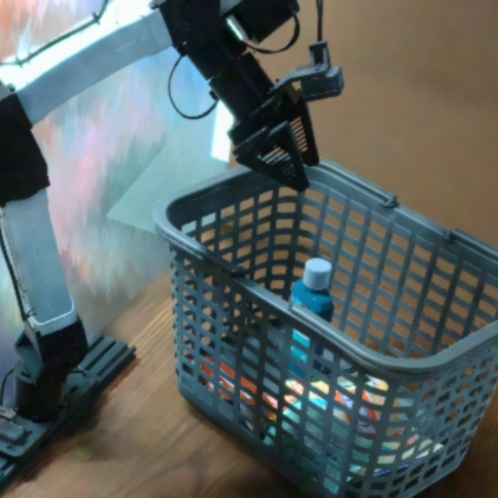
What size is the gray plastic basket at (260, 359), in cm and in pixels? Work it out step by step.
Real size ≈ 45.2 cm
Edge pixels: (152, 225), (482, 416)
Apparent size = √((482 − 152)² + (416 − 225)²) = 381 px
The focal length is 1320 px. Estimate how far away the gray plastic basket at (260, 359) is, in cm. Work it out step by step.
Distance = focal length × real size ÷ apparent size = 1320 × 45.2 ÷ 381 = 156.6 cm
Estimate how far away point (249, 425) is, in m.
1.671
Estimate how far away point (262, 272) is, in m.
2.030
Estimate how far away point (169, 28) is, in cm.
138.9
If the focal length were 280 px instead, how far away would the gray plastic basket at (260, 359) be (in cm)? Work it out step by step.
Distance = focal length × real size ÷ apparent size = 280 × 45.2 ÷ 381 = 33.2 cm
